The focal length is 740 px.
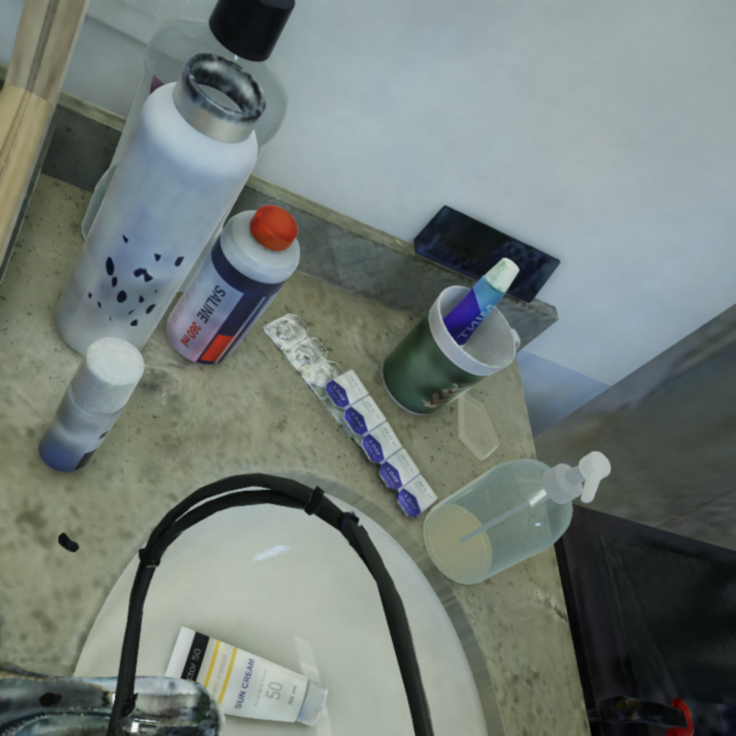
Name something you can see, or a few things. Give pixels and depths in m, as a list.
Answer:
- small cylindrical container (64, 438): 0.478 m
- clear soap pump bottle (490, 538): 0.590 m
- large white bottle (212, 147): 0.425 m
- white tube (229, 683): 0.618 m
- phone (469, 235): 0.733 m

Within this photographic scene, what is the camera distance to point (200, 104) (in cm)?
40.8

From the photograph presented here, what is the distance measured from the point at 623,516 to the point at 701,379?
0.463 metres

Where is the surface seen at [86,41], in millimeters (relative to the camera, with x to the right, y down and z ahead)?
(-217, -251, 570)

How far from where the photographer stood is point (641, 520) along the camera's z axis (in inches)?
57.89

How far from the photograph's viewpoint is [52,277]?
1.933 feet

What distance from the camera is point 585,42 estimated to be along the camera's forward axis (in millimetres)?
583

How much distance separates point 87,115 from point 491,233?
38.2 cm

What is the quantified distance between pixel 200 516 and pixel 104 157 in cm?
44.5

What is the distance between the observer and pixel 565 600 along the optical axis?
2.418 feet

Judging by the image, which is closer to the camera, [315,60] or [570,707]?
[315,60]

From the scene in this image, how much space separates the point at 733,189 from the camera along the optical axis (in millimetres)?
707

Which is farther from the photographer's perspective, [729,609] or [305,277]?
[729,609]

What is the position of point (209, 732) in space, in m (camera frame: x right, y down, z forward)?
(-0.086, 0.198, 0.402)

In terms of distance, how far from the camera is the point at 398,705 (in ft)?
2.167

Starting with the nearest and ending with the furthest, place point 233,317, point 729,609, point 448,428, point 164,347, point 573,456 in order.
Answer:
point 233,317 < point 164,347 < point 448,428 < point 729,609 < point 573,456

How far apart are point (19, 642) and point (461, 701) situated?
14.56 inches

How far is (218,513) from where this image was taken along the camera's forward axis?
0.630m
